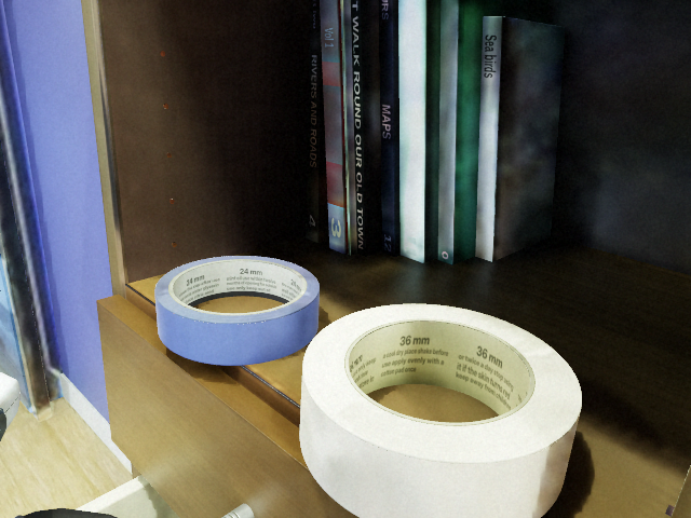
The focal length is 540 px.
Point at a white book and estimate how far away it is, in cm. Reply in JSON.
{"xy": [418, 151], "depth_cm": 41.3}
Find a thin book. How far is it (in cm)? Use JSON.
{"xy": [336, 105], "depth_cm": 41.2}
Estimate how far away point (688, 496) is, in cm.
13.8
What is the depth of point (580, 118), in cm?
47.9
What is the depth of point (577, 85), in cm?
47.5
